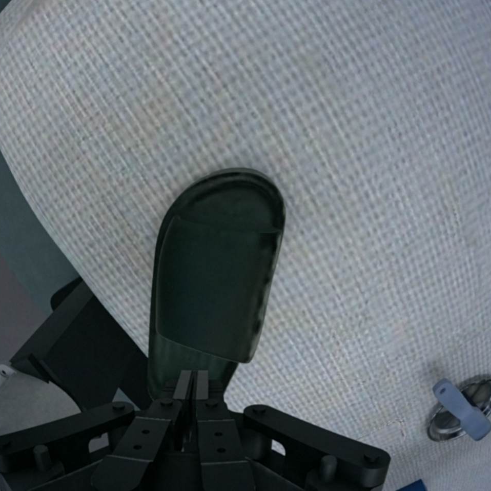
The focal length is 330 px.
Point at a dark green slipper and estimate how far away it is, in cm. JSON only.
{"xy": [201, 320], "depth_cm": 25.6}
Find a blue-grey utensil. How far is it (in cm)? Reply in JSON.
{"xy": [471, 412], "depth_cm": 32.1}
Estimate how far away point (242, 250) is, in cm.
25.6
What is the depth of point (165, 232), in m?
0.28
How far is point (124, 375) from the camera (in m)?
1.13
